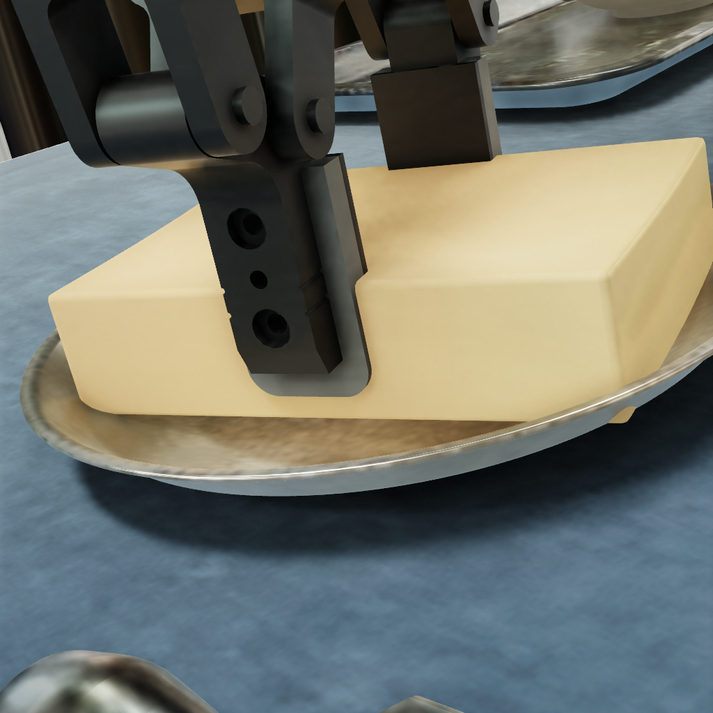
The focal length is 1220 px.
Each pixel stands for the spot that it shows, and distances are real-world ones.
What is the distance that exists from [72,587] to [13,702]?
6.9 centimetres

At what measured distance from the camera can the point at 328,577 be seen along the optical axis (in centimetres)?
16.8

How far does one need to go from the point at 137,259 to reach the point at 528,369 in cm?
8.2

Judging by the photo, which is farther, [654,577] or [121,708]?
[654,577]

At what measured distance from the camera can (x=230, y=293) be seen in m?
0.185

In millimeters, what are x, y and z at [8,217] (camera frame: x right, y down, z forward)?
(-120, -48, 422)

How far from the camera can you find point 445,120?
23.6 cm

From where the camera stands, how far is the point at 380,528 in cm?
17.8

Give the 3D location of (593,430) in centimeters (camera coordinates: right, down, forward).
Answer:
(3.7, 1.2, 19.2)

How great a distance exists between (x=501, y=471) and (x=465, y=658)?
1.78 inches

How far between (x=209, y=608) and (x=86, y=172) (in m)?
0.330

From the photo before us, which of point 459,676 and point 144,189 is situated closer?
point 459,676

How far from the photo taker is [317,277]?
183 mm

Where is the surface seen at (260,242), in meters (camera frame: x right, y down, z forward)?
(-0.014, -0.017, 0.181)

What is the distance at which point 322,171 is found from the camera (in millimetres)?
177

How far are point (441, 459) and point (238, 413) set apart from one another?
0.052 m

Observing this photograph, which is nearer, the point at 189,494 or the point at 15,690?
the point at 15,690

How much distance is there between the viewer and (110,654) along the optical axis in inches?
4.66

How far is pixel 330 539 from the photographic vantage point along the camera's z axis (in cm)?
17.8

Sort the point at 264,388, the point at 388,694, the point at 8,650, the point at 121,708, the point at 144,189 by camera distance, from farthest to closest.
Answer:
the point at 144,189
the point at 264,388
the point at 8,650
the point at 388,694
the point at 121,708

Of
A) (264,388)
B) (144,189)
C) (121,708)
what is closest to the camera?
(121,708)

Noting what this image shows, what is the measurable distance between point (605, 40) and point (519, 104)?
10.3 centimetres

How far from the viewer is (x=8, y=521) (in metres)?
0.205
